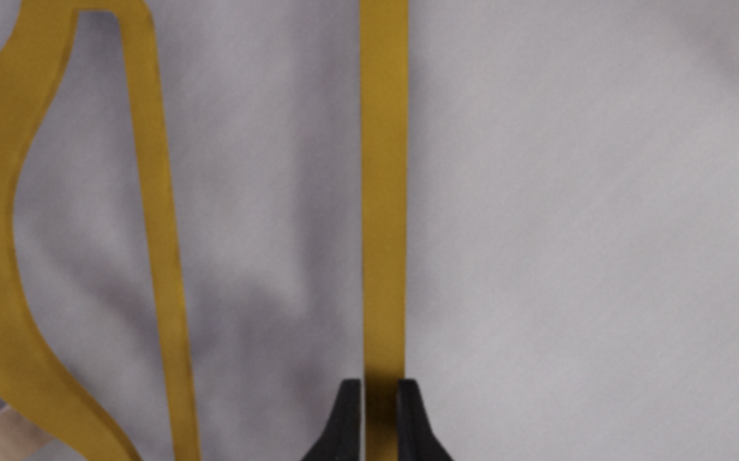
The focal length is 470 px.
Is pixel x=539, y=148 further back in the scene than pixel x=211, y=305? no
Is pixel x=513, y=403 further back in the scene than pixel x=311, y=47? yes
Along the viewing direction, how far away is pixel x=31, y=206, in m? Digits only. 0.177
